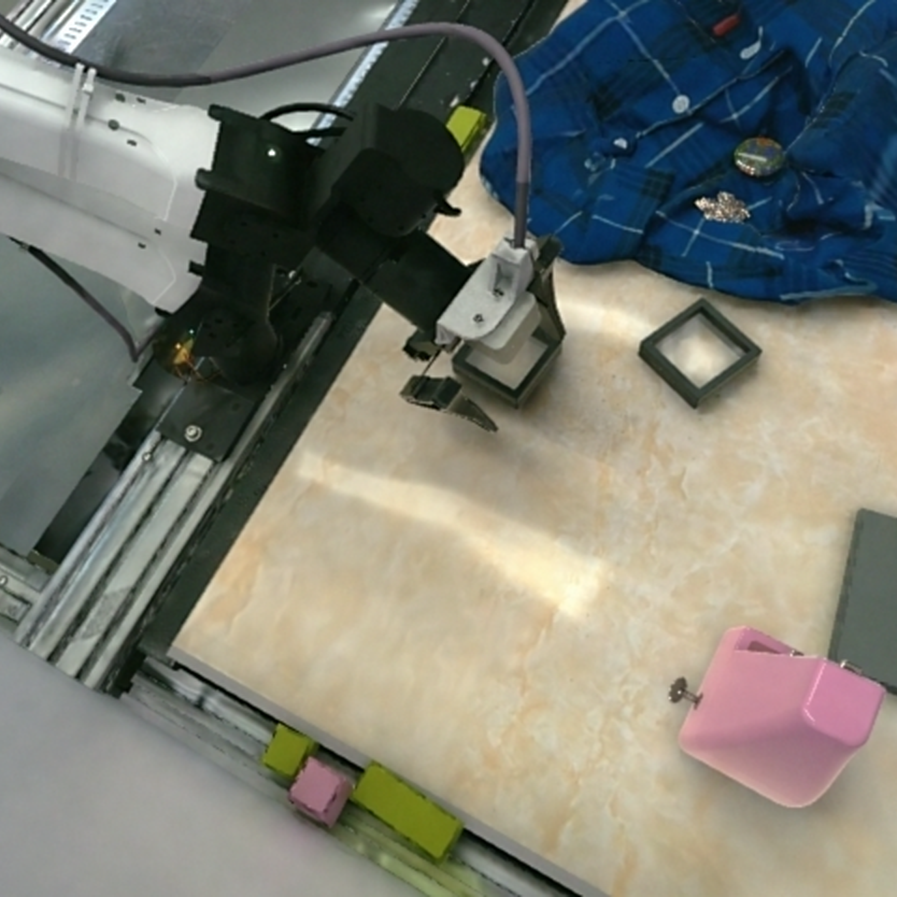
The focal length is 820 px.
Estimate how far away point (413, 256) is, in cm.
55.8
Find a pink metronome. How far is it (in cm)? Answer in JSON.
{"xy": [759, 711], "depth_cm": 44.3}
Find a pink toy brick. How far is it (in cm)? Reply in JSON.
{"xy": [316, 789], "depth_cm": 57.3}
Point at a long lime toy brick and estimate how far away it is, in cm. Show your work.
Pixel: (427, 836)
Edge pixels: (360, 779), (453, 845)
Apparent size = √((453 - 360)² + (845 - 779)²) = 114 px
True size ≈ 7.9 cm
Depth = focal length · true size / apparent size = 820 · 7.9 / 114 = 56.8 cm
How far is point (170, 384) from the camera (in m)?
0.82
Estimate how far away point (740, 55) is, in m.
0.75
